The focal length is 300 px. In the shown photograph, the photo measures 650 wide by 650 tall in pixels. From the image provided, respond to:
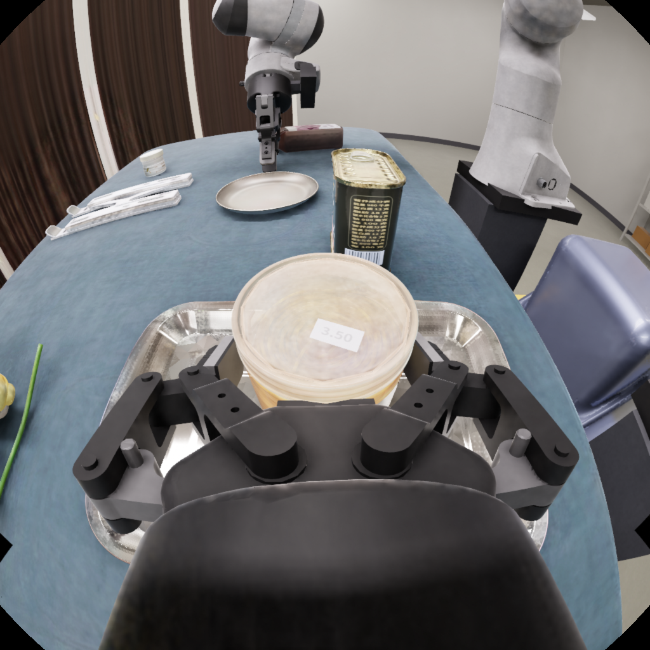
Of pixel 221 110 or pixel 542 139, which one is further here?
pixel 221 110

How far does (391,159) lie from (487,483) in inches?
9.84

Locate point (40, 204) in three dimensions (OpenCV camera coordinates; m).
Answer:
(-0.879, -0.371, 0.554)

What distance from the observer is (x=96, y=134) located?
1.926 feet

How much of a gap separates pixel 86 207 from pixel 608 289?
0.843 meters

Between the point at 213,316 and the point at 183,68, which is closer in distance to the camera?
the point at 213,316

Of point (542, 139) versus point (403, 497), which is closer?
point (403, 497)

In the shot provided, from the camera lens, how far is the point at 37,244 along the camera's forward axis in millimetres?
605

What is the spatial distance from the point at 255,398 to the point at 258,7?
0.515 meters

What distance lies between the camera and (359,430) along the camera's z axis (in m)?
0.076

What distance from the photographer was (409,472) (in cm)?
6.1

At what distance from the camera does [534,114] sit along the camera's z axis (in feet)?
0.929

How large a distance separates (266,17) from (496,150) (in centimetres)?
41.5

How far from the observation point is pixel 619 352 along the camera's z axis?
216 millimetres

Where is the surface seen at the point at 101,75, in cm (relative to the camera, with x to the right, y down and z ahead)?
(-70.8, -79.0, 49.9)

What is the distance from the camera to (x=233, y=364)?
13.5 centimetres

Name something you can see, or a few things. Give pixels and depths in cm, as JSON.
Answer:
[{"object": "plate", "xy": [300, 187], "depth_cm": 38.9}, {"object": "can", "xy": [365, 230], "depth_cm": 21.0}, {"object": "tulip", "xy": [26, 411], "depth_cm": 14.3}, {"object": "juice bottle", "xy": [298, 140], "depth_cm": 51.2}, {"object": "white folding laptop stand", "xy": [127, 196], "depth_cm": 40.9}]

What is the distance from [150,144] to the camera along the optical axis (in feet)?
2.752
